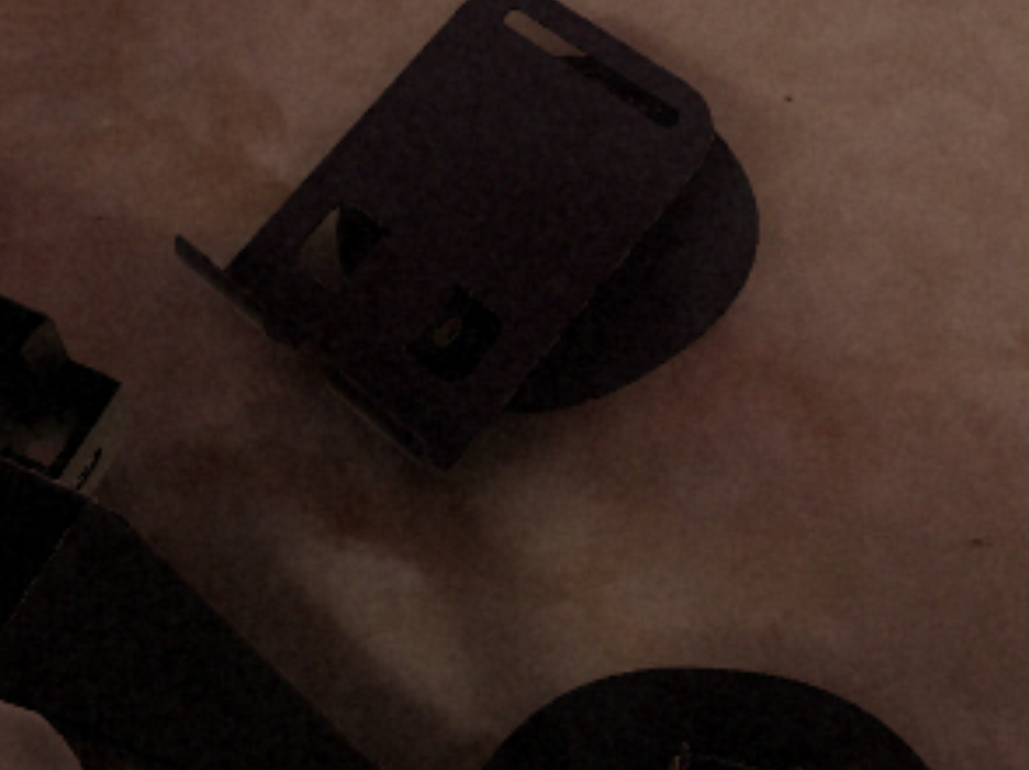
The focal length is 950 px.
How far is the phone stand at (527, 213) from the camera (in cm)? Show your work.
True size ≈ 8.1 cm
Edges: (325, 378), (687, 84)
Apparent size = √((687 − 325)² + (378 − 84)²) = 466 px
Depth = focal length × true size / apparent size = 950 × 8.1 / 466 = 16.5 cm
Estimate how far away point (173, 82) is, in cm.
22.0
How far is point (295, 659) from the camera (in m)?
0.16
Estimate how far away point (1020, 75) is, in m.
0.21
